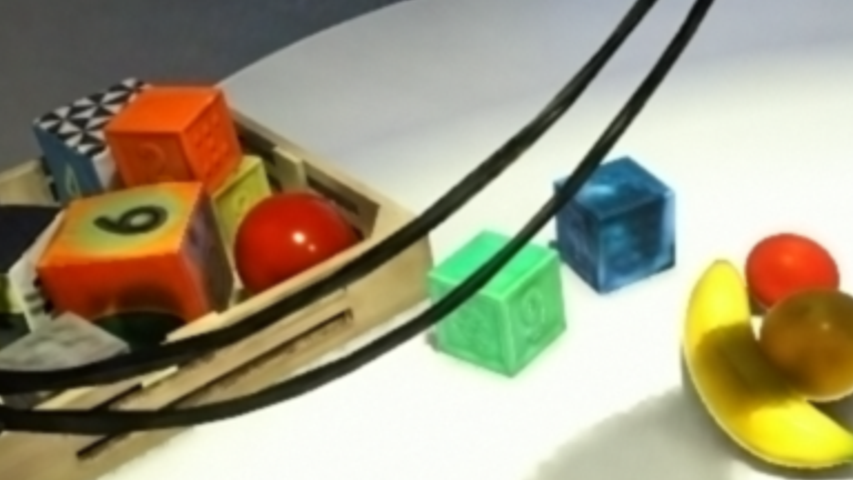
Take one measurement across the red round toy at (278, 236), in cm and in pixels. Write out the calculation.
Real size ≈ 6.6 cm
Opposite edges: (234, 259), (336, 209)
Size in the image = √((336 - 234)² + (259 - 209)²) = 114 px
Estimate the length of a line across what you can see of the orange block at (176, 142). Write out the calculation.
Real size ≈ 8.0 cm
Opposite edges: (107, 142), (237, 142)
Size in the image = 237 - 107 = 130 px
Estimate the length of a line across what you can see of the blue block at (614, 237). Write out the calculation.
Real size ≈ 7.6 cm
Opposite edges: (579, 276), (666, 184)
Size in the image = √((666 - 579)² + (276 - 184)²) = 127 px
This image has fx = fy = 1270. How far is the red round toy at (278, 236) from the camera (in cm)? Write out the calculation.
Distance = focal length · real size / size in the image = 1270 · 6.6 / 114 = 73.5 cm
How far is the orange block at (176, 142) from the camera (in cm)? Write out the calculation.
Distance = focal length · real size / size in the image = 1270 · 8.0 / 130 = 78.2 cm
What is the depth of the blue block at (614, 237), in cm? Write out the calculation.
Distance = focal length · real size / size in the image = 1270 · 7.6 / 127 = 76.0 cm
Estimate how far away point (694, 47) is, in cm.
102.3
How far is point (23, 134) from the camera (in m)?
1.239
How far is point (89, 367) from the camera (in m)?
0.308
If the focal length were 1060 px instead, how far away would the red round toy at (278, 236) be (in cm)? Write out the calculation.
Distance = focal length · real size / size in the image = 1060 · 6.6 / 114 = 61.4 cm
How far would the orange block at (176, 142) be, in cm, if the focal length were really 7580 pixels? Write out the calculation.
Distance = focal length · real size / size in the image = 7580 · 8.0 / 130 = 466.5 cm
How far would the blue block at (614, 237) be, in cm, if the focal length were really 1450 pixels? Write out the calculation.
Distance = focal length · real size / size in the image = 1450 · 7.6 / 127 = 86.8 cm
